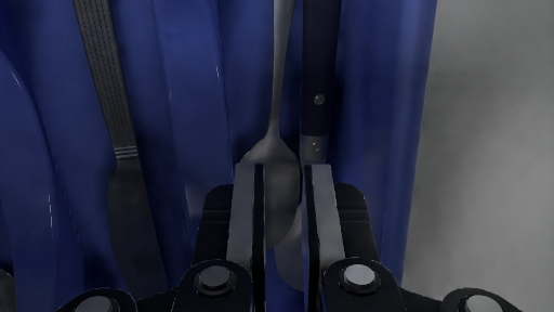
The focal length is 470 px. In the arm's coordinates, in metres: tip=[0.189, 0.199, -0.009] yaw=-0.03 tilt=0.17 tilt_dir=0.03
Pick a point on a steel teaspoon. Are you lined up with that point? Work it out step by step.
Steel teaspoon: at (284, 207)
Where the gripper would land: (249, 93)
Gap right in the image ≈ 0.012 m
Gap up in the image ≈ -0.050 m
Image right, in the arm's axes = (cos(yaw), sin(yaw)) = (cos(-0.03), sin(-0.03)) = (1.000, -0.030)
Image up, in the arm's axes = (-sin(yaw), cos(yaw)) = (0.030, 1.000)
Move = gap right * image right + gap up * image up = 0.012 * (1.000, -0.030) + (-0.050) * (0.030, 1.000) = (0.011, -0.050) m
New position = tip + move = (0.189, 0.199) + (0.011, -0.050) = (0.200, 0.149) m
Length of the move = sqrt(0.011^2 + (-0.050)^2) = 0.051 m
Lined up (within 0.02 m)? 0.051 >= 0.02, so no
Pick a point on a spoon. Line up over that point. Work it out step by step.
Spoon: at (312, 83)
Where the gripper would land: (249, 93)
Gap right in the image ≈ 0.022 m
Gap up in the image ≈ 0.007 m
Image right, in the arm's axes = (cos(yaw), sin(yaw)) = (cos(-0.03), sin(-0.03)) = (1.000, -0.030)
Image up, in the arm's axes = (-sin(yaw), cos(yaw)) = (0.030, 1.000)
Move = gap right * image right + gap up * image up = 0.022 * (1.000, -0.030) + 0.007 * (0.030, 1.000) = (0.022, 0.006) m
New position = tip + move = (0.189, 0.199) + (0.022, 0.006) = (0.211, 0.205) m
Length of the move = sqrt(0.022^2 + 0.006^2) = 0.023 m
Already lined up (within 0.02 m)? 0.023 >= 0.02, so no
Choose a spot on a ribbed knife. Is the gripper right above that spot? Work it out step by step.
Ribbed knife: at (144, 252)
Where the gripper would land: (249, 93)
Gap right in the image ≈ -0.049 m
Gap up in the image ≈ -0.068 m
Image right, in the arm's axes = (cos(yaw), sin(yaw)) = (cos(-0.03), sin(-0.03)) = (1.000, -0.030)
Image up, in the arm's axes = (-sin(yaw), cos(yaw)) = (0.030, 1.000)
Move = gap right * image right + gap up * image up = -0.049 * (1.000, -0.030) + (-0.068) * (0.030, 1.000) = (-0.051, -0.067) m
New position = tip + move = (0.189, 0.199) + (-0.051, -0.067) = (0.138, 0.132) m
Length of the move = sqrt((-0.051)^2 + (-0.067)^2) = 0.084 m
Lined up (within 0.02 m)? 0.084 >= 0.02, so no
